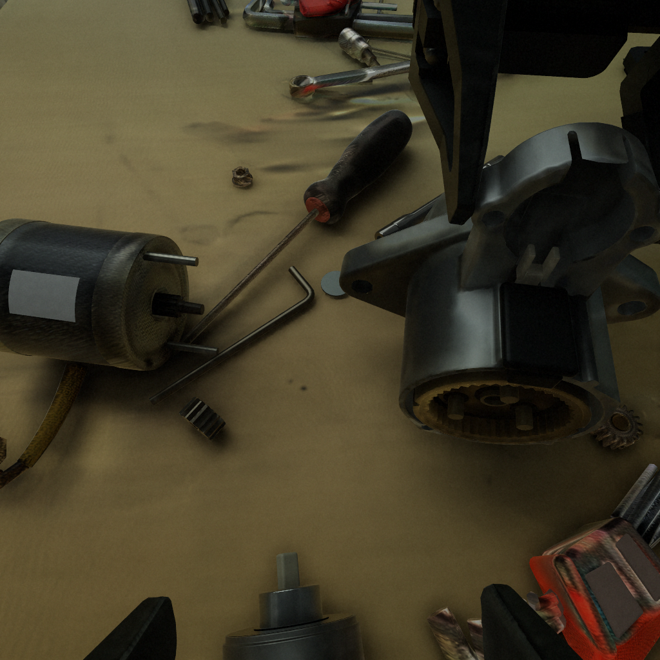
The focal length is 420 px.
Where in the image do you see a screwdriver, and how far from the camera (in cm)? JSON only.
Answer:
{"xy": [354, 174], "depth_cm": 28.1}

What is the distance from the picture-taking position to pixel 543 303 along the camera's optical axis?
0.436 feet

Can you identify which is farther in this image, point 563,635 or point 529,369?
point 563,635

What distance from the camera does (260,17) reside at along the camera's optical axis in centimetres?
41.8

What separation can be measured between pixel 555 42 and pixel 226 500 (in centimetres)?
22.8

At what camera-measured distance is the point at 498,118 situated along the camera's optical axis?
1.133ft

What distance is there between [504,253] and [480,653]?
0.148m

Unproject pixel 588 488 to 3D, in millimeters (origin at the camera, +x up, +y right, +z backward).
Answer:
(-75, 122, -200)

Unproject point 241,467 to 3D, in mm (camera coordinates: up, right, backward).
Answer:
(-68, -44, -208)

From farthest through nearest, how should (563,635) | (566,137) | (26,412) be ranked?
(26,412) > (563,635) > (566,137)

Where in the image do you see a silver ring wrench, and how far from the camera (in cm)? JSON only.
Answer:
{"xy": [299, 88], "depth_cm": 35.3}

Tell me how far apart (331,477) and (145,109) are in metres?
0.342

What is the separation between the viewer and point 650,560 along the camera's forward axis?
0.161 meters

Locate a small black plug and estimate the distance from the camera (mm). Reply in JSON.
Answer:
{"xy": [543, 314], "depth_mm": 131}

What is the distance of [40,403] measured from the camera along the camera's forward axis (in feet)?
0.744

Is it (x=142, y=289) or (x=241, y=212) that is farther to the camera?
(x=241, y=212)

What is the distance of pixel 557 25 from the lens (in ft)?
0.474

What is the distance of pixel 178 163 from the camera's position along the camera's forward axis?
324 millimetres

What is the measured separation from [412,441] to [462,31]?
0.555ft

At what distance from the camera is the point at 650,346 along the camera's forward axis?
23.8 cm
